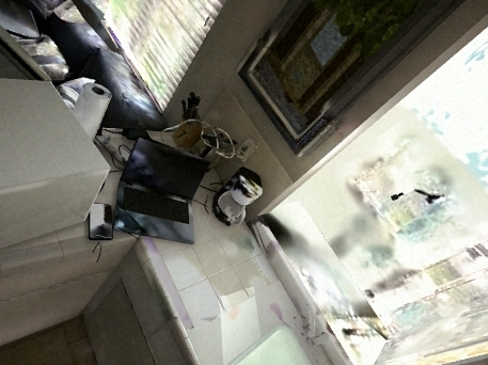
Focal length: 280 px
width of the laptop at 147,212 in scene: 0.32 m
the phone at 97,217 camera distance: 1.02 m
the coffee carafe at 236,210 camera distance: 1.36 m
